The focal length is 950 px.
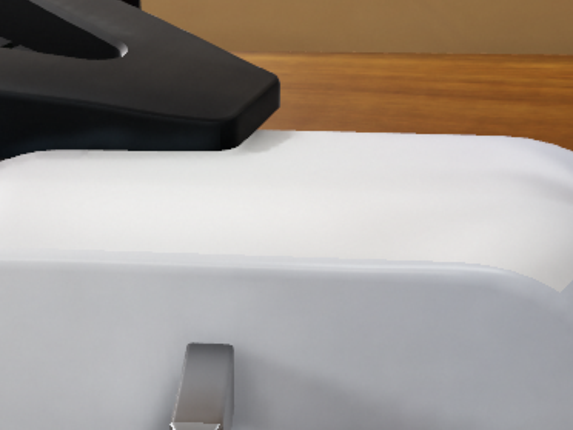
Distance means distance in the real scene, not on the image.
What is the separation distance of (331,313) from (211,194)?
0.013 metres

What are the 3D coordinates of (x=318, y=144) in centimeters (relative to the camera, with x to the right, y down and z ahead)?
(0.3, -0.6, 8.6)

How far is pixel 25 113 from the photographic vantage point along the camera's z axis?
0.081 meters

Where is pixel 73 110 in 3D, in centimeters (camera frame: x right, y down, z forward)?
(-1.9, -0.9, 8.1)

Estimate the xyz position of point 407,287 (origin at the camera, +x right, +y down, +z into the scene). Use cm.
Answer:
(0.9, 0.5, 6.9)

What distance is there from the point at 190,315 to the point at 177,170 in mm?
14

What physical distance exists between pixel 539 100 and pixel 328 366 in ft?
1.144

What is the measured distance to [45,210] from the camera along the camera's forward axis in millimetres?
72

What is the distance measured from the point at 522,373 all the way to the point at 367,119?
36.6 centimetres

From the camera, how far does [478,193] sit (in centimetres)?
7.5

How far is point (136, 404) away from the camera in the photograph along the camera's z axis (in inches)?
2.94

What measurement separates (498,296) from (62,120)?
4.0 centimetres

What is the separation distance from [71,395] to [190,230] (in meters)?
0.017

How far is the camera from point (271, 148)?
0.085 m

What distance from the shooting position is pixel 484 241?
7.0cm

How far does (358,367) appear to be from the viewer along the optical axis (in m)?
0.072

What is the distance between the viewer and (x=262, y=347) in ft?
0.235

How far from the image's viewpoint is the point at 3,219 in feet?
0.234
